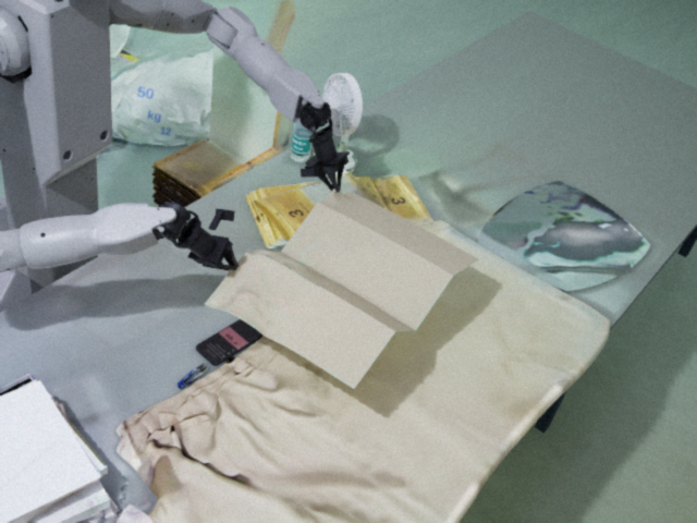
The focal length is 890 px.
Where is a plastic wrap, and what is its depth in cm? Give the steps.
Pixel: (582, 235)
Edge pixels: (506, 203), (624, 272)
Size in pixels = sqrt((624 - 506)^2 + (272 - 203)^2) = 137 px
True size ≈ 42.8 cm
Distance from the camera = focal length * true size / size in pixels = 890 * 42.8 / 137 = 278.0 cm
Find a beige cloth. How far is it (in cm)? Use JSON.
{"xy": [358, 305], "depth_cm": 206.2}
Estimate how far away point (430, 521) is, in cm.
192.8
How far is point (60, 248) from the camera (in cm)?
188.6
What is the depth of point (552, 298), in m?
2.543
